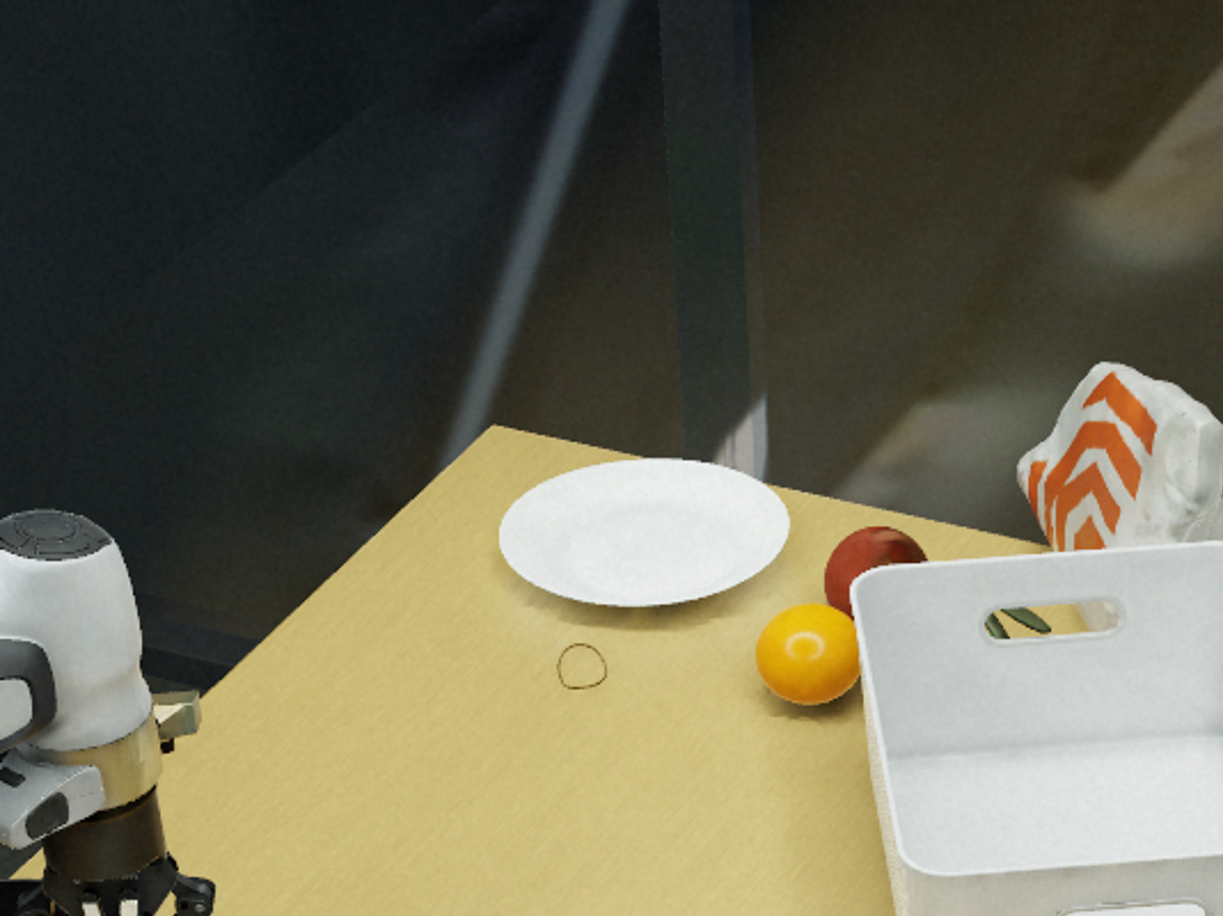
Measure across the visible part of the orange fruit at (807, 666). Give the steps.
True span ≈ 7.5 cm
Opposite edges: (802, 604), (811, 705)
Span in the image = √((811 - 802)² + (705 - 604)²) = 101 px
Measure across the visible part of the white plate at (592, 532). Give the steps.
True span ≈ 22.6 cm
Opposite edges: (499, 533), (787, 533)
Span in the image = 787 - 499 = 288 px
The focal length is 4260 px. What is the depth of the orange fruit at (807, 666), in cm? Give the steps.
Distance = focal length · true span / span in the image = 4260 · 7.5 / 101 = 316.3 cm
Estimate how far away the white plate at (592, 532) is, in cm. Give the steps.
Distance = focal length · true span / span in the image = 4260 · 22.6 / 288 = 334.3 cm
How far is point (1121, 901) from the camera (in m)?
2.740
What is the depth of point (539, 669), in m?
3.219
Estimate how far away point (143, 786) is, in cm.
261.0
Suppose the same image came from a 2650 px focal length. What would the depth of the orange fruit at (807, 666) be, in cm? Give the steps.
Distance = focal length · true span / span in the image = 2650 · 7.5 / 101 = 196.8 cm
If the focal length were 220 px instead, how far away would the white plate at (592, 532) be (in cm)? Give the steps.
Distance = focal length · true span / span in the image = 220 · 22.6 / 288 = 17.3 cm
